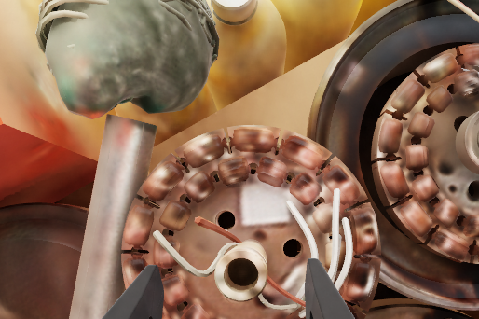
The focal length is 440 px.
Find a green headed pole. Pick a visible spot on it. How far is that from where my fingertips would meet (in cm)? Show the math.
Where the fingertips would meet: at (233, 274), depth ≈ 13.4 cm
Green headed pole: at (156, 3), depth ≈ 19.8 cm
Forward = object depth - fingertip depth = 19.8 - 13.4 = 6.4 cm
Right of the fingertips ≈ -3.9 cm
Down from the fingertips ≈ -11.5 cm
Distance = sqrt(forward^2 + right^2 + down^2) = sqrt(6.4^2 + (-3.9)^2 + (-11.5)^2) = 13.7 cm
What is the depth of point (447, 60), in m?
0.237
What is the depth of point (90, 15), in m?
0.191
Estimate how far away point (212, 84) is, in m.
0.365
